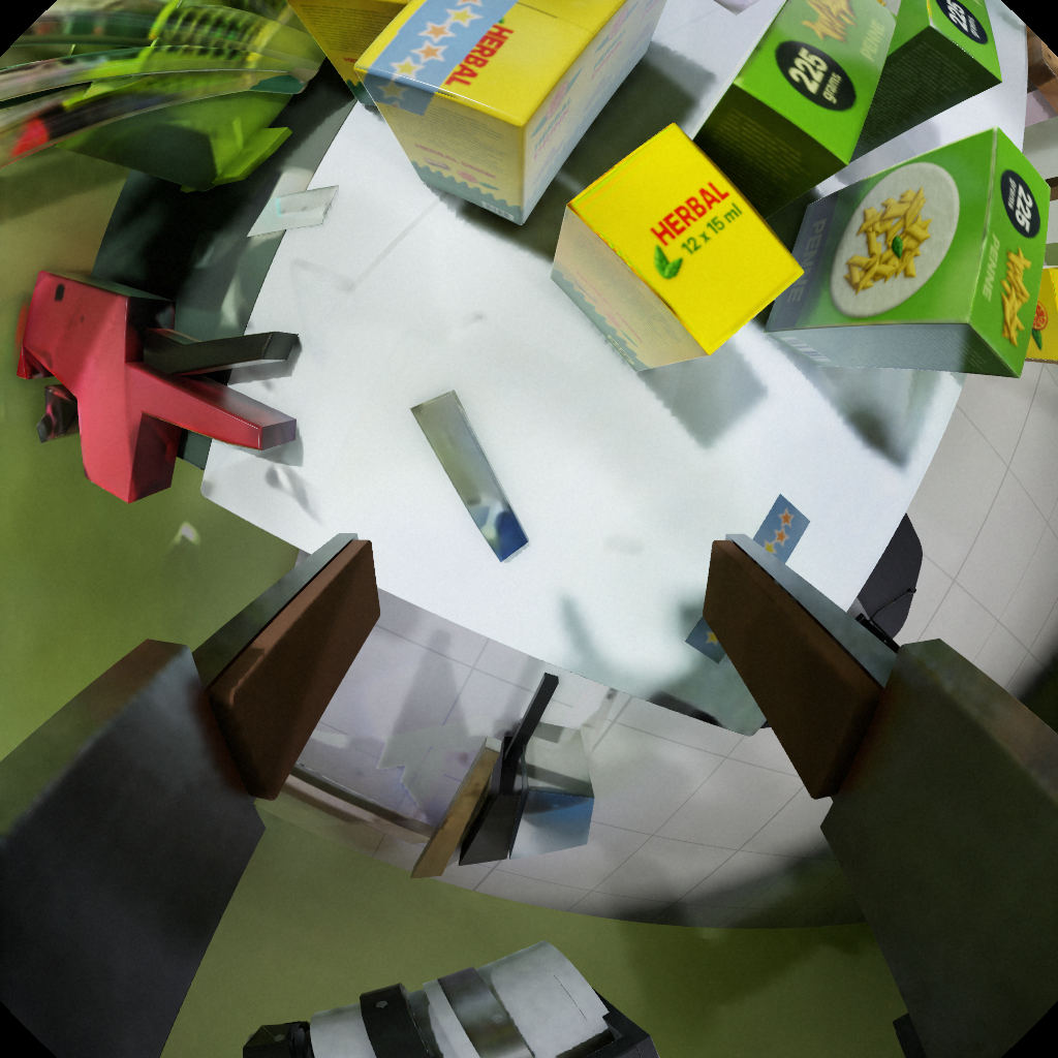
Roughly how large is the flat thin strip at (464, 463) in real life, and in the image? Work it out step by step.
Physical span: about 9.5 cm
Edges: (431, 398), (510, 555)
Apparent span = sqrt((510 - 431)^2 + (555 - 398)^2) = 176 px
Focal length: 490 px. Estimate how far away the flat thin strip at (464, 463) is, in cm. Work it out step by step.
Depth = focal length * physical span / apparent span = 490 * 9.5 / 176 = 26.4 cm
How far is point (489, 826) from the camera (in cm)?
104.8
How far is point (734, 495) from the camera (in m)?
0.27
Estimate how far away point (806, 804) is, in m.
1.35
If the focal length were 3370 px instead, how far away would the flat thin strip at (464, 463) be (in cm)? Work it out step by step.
Depth = focal length * physical span / apparent span = 3370 * 9.5 / 176 = 181.9 cm
